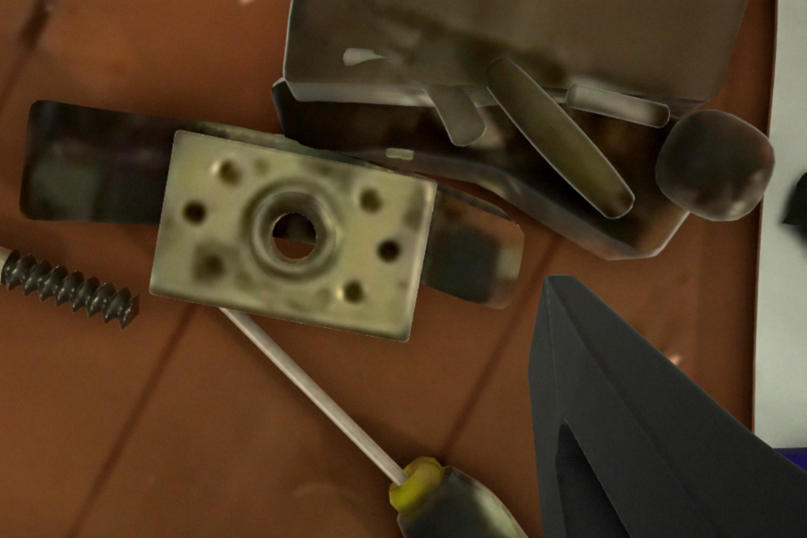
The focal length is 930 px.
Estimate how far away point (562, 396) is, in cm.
8.5
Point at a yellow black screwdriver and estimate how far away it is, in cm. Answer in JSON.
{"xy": [456, 506], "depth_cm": 18.2}
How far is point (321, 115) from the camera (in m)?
0.162
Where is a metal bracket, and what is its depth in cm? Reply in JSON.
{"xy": [223, 213], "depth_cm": 16.0}
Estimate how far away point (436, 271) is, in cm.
16.6
